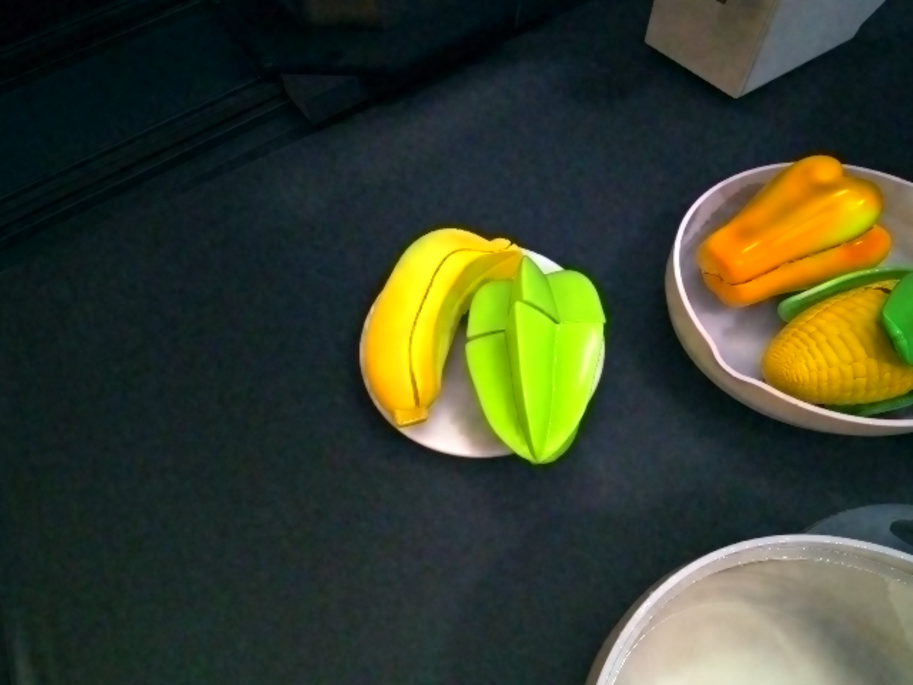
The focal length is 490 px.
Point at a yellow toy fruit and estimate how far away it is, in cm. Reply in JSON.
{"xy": [420, 293], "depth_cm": 18.0}
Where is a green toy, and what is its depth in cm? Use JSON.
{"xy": [531, 391], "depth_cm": 14.8}
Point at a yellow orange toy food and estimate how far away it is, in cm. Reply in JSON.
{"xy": [838, 257], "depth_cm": 17.6}
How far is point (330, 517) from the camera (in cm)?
18.4
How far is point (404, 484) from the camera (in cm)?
18.7
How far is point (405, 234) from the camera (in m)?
0.249
